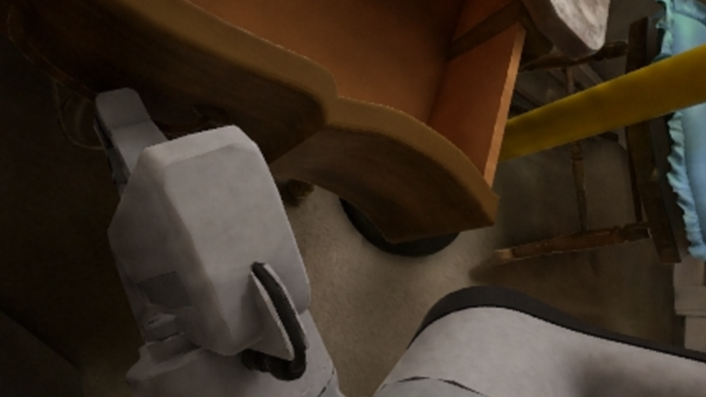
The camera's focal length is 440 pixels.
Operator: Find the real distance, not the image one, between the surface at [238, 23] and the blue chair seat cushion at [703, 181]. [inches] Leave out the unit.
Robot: 29.2
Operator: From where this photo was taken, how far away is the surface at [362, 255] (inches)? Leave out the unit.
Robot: 32.7
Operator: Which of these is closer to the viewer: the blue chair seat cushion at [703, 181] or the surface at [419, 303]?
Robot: blue chair seat cushion at [703, 181]
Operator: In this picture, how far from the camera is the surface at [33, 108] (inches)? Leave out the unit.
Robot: 24.3
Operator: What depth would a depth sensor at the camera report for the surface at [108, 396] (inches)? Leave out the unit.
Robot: 23.5
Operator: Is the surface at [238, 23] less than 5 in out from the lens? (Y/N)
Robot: N
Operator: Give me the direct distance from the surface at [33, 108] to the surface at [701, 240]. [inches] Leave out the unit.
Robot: 38.9
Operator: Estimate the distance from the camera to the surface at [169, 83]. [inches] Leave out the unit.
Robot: 8.6
